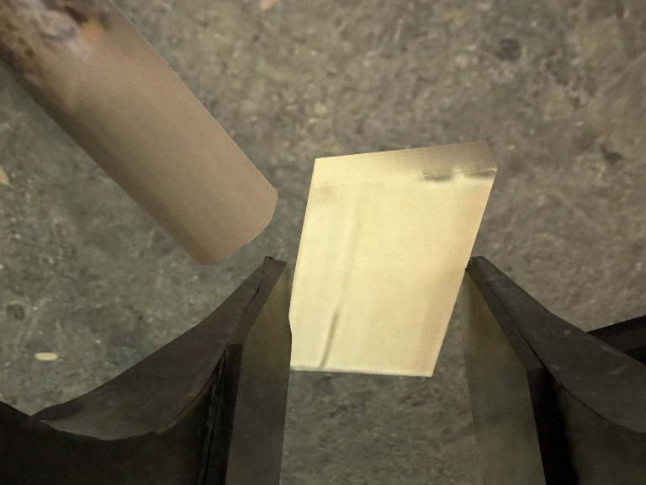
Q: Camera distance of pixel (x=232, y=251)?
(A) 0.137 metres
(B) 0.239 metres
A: B
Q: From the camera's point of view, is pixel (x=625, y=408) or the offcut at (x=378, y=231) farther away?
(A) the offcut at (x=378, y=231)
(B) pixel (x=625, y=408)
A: A
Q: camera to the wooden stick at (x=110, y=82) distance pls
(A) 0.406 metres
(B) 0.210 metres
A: B
